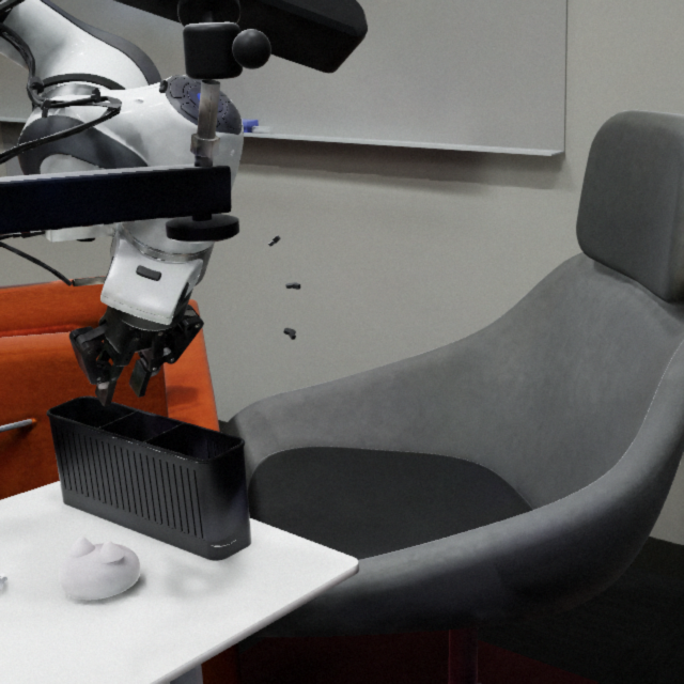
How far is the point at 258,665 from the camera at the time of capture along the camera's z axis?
216.3 centimetres

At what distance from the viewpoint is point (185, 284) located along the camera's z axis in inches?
38.61

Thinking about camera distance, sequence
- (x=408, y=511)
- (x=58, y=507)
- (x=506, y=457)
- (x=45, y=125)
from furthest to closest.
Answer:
(x=506, y=457), (x=408, y=511), (x=58, y=507), (x=45, y=125)

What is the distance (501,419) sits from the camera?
2.03 meters

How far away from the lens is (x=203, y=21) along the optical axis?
1.768 ft

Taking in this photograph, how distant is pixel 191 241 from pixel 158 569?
640 mm

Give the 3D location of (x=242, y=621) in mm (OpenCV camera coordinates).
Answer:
(-90, 252, 1021)

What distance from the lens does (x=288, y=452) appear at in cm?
196.0

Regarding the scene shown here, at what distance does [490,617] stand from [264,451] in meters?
0.63

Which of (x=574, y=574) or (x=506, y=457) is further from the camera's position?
(x=506, y=457)

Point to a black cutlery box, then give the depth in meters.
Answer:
(153, 472), 1.151 meters

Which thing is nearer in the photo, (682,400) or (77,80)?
(77,80)

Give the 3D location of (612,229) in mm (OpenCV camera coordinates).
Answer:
(423, -176, 1772)

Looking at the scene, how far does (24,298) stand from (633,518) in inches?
35.36

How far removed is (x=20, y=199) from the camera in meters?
0.49

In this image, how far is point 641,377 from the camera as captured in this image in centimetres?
160.4

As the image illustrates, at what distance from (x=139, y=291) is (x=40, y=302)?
2.359 ft

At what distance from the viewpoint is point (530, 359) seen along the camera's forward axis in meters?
2.00
